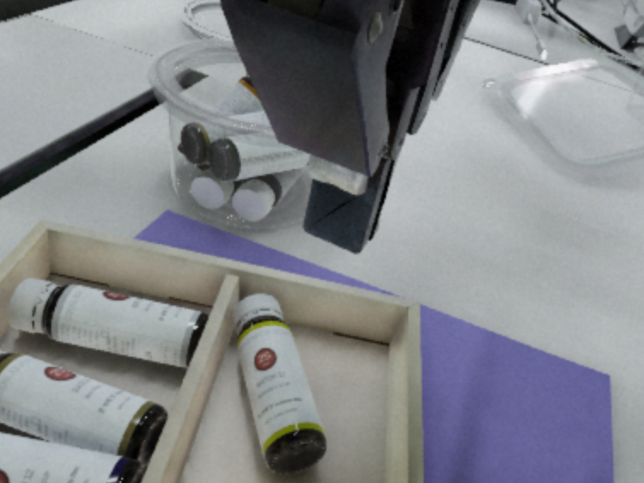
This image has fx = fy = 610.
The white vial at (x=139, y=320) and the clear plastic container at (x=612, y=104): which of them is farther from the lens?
the clear plastic container
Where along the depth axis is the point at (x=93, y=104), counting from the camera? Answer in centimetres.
44.0cm
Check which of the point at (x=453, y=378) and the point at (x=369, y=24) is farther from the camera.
the point at (x=453, y=378)
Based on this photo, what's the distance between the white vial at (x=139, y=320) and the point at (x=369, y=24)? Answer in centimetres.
18.5cm
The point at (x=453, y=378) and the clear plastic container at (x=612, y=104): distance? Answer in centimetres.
38.6cm
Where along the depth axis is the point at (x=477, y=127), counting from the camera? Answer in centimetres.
53.6cm
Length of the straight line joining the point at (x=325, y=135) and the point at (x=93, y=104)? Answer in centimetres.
35.0cm
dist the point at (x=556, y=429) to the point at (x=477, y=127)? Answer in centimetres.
32.5cm
